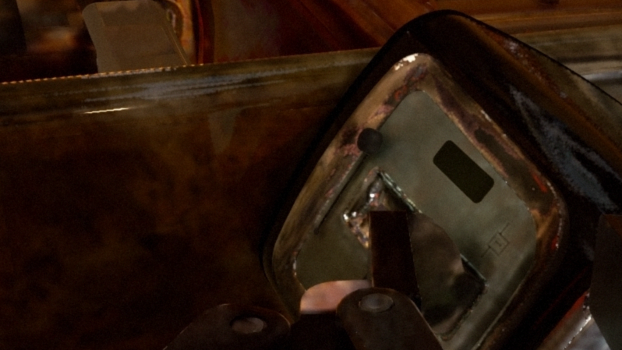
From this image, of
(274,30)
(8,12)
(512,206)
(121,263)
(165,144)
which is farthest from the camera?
(8,12)

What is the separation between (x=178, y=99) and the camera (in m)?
0.395

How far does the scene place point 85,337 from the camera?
1.455 ft

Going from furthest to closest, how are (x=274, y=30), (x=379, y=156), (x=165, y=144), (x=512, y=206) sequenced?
(x=274, y=30) → (x=165, y=144) → (x=379, y=156) → (x=512, y=206)

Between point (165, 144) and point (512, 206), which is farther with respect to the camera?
point (165, 144)

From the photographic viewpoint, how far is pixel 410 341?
0.112 m

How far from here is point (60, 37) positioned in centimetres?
71.8

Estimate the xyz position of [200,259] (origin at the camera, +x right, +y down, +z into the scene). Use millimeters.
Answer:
(-58, 44, 443)

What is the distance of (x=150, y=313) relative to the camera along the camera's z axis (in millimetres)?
450

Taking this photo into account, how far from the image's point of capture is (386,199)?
367 mm

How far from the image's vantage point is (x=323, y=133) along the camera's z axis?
41.3 centimetres

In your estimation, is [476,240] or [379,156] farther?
[379,156]

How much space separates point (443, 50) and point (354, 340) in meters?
0.279

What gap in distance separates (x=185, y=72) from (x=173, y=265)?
4.04 inches

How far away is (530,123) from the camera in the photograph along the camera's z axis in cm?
32.8

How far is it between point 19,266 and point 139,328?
0.076 metres

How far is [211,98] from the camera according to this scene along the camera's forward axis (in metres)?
0.400

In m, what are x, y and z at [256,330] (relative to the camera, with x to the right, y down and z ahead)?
(-0.007, 0.021, 0.117)

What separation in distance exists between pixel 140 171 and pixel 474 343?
18.1 centimetres

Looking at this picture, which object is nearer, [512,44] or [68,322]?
[512,44]

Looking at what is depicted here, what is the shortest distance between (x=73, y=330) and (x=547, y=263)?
256 millimetres

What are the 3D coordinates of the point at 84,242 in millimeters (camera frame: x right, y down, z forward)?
(-110, 33, 414)

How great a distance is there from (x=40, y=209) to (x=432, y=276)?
0.629 ft
